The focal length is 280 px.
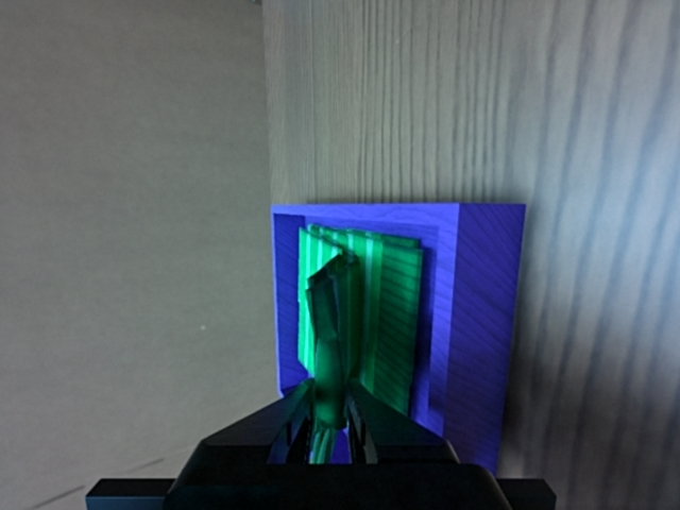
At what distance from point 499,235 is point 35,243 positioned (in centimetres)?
45.7

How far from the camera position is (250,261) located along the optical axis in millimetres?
436

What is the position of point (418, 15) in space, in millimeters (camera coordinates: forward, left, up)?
(153, -42, 129)

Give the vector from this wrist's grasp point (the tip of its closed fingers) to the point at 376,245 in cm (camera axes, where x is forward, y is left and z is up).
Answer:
(3.9, -2.8, 7.3)

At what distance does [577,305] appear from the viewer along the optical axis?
10.0 cm

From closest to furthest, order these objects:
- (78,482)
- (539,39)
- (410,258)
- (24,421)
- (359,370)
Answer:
(539,39)
(410,258)
(359,370)
(24,421)
(78,482)

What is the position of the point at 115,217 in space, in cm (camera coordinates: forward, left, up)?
(35.2, 27.9, 4.7)

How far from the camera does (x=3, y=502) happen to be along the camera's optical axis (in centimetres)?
33.3

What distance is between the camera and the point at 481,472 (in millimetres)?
61

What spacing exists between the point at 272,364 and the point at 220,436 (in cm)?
43.1

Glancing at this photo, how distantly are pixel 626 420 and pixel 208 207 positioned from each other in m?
0.432

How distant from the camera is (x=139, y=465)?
39.7cm

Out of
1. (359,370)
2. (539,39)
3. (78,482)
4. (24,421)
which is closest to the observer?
(539,39)

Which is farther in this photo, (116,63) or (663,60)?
(116,63)

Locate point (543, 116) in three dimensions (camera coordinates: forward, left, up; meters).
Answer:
(0.105, -0.075, 0.051)

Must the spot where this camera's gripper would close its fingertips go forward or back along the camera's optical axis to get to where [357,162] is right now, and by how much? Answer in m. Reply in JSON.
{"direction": "forward", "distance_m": 0.076}

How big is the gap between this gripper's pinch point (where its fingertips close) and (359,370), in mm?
76

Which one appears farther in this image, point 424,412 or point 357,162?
point 357,162

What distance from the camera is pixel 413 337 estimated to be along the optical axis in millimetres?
158

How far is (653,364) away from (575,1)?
0.387 ft

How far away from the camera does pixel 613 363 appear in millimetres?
92

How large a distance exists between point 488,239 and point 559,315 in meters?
0.039

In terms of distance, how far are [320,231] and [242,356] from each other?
0.976ft

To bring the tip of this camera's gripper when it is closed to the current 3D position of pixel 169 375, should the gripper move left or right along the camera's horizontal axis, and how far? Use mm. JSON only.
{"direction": "left", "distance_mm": 237}

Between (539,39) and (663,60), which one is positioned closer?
(663,60)

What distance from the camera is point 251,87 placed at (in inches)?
16.04

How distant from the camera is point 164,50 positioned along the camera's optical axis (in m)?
0.355
